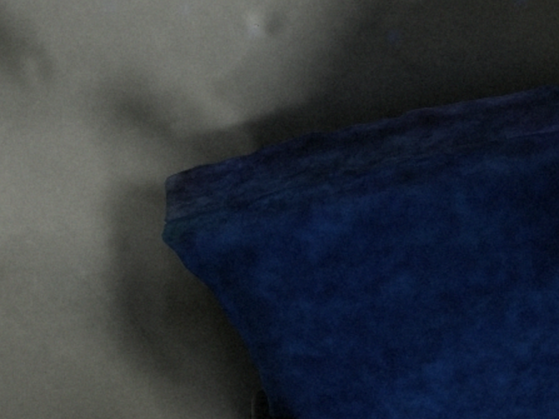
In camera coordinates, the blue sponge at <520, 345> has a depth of 13.9 centimeters.
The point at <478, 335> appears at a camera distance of 13.8 centimeters.
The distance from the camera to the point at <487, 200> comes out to 12.7 centimeters.
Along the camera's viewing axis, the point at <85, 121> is 15.4 centimeters out.
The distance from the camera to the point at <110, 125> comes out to 15.5 centimeters.
